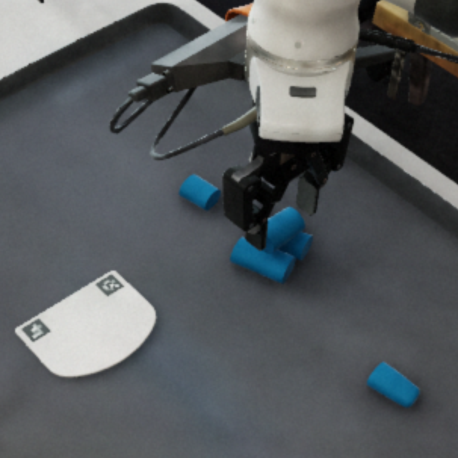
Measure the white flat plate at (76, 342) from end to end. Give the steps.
Physical size ~ 11.9 cm
Edges: (42, 361), (144, 298)
Apparent size = sqrt((144 - 42)**2 + (361 - 298)**2) = 120 px
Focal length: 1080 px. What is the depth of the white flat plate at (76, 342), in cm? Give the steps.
Distance = focal length * physical size / apparent size = 1080 * 11.9 / 120 = 107.1 cm
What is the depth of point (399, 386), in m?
0.967
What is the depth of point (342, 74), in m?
0.832
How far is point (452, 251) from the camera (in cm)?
109.4
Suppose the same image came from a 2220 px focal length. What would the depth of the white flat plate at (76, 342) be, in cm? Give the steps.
Distance = focal length * physical size / apparent size = 2220 * 11.9 / 120 = 220.2 cm
